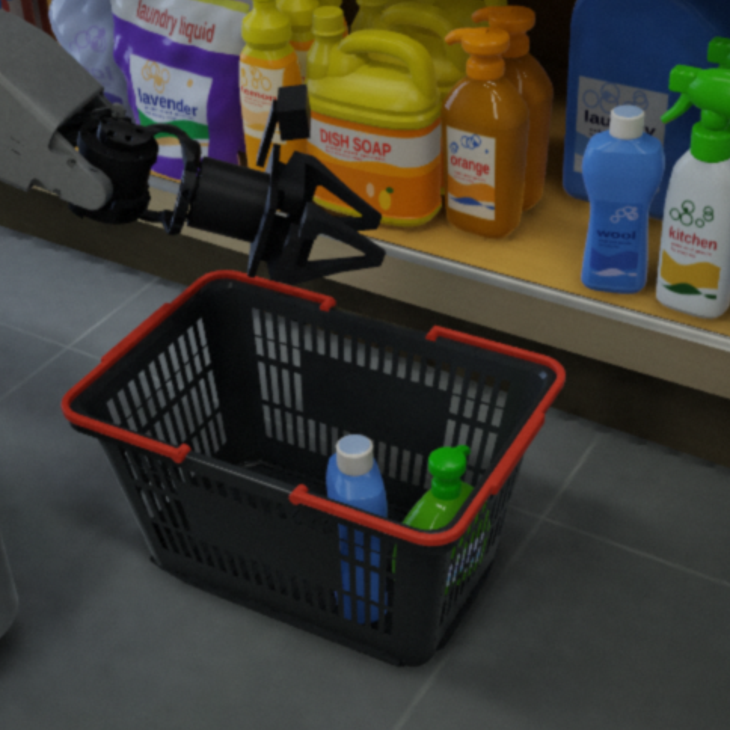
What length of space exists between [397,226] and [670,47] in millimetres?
328

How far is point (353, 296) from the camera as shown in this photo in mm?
1443

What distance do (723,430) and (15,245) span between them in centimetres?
92.8

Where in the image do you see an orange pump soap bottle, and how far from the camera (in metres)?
(468, 141), 1.287 metres

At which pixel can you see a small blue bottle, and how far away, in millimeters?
(616, 189), 1182 millimeters

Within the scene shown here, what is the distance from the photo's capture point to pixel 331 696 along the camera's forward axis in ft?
3.499

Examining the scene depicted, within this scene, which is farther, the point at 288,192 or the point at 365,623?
the point at 365,623

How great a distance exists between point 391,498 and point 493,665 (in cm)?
21.3

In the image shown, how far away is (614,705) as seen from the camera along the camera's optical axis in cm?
105.2

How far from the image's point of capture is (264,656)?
1102mm

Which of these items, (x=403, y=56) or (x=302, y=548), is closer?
(x=302, y=548)

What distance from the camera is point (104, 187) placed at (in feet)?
3.172

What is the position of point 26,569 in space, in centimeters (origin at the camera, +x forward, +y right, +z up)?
(119.5, -31.5, -19.0)

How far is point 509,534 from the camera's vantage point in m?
1.216

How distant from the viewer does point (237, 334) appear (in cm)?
124.3

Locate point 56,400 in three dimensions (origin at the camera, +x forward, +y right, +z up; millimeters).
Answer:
(1403, -336, -39)

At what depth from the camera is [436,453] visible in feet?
3.589

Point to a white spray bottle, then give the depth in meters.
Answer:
(690, 278), 1.189 meters

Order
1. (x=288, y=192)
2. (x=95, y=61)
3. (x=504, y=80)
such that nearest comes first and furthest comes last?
1. (x=288, y=192)
2. (x=504, y=80)
3. (x=95, y=61)

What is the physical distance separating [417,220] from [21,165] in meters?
0.492
